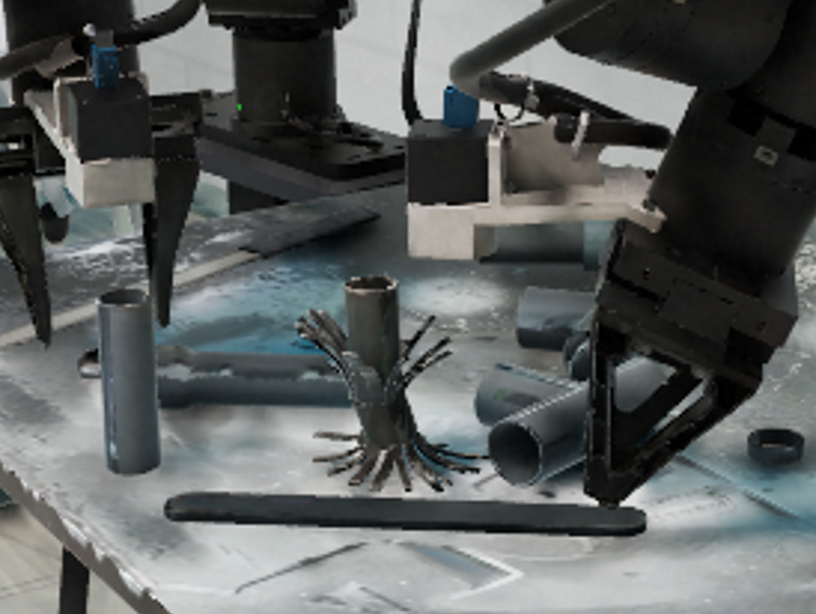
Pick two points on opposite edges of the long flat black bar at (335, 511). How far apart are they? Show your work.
Real size ~ 18.0 cm
Edges: (164, 505), (645, 522)
Size in pixels = sqrt((645 - 164)**2 + (522 - 505)**2) = 481 px
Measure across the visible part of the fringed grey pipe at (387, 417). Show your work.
Real size ~ 8.3 cm
Edges: (346, 283), (410, 491)
Size in pixels = sqrt((410 - 346)**2 + (491 - 283)**2) = 218 px
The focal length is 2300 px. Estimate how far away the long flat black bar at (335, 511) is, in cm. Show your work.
Depth = focal length * real size / size in pixels = 2300 * 18.0 / 481 = 86.1 cm
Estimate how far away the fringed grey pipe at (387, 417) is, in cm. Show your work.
Depth = focal length * real size / size in pixels = 2300 * 8.3 / 218 = 87.6 cm
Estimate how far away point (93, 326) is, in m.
1.08
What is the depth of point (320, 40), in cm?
137.1
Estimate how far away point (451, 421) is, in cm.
95.6
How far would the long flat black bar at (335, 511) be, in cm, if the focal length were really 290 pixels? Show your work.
Depth = focal length * real size / size in pixels = 290 * 18.0 / 481 = 10.9 cm
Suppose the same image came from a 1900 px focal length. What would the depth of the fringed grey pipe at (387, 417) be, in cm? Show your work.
Depth = focal length * real size / size in pixels = 1900 * 8.3 / 218 = 72.3 cm
